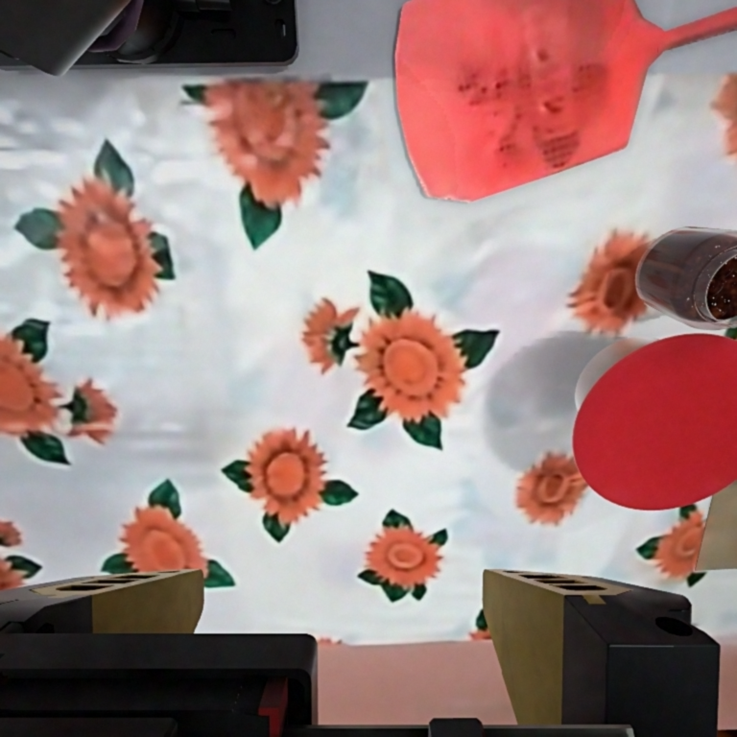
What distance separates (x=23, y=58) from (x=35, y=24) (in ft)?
0.051

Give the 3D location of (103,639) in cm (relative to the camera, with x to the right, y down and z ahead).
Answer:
(-4.3, 4.4, 7.3)

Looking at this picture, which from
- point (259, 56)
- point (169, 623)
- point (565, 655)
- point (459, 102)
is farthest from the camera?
point (459, 102)

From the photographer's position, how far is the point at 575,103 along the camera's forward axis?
30.3 centimetres

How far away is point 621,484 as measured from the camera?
0.326 metres

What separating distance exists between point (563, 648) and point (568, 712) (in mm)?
12

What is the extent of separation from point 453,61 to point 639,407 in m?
0.259

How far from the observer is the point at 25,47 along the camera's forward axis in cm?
17.9

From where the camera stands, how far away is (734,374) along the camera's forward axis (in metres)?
0.295

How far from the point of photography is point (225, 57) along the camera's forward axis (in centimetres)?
28.2

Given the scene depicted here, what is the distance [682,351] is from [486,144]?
0.189 meters

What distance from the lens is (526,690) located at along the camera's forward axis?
116 millimetres

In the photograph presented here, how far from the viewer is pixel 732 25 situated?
0.287 meters

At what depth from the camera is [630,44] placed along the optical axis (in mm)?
291

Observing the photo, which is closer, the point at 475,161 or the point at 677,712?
the point at 677,712

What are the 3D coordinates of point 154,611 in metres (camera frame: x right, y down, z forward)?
(-0.057, 0.065, 0.121)

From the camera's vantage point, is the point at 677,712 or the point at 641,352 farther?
the point at 641,352
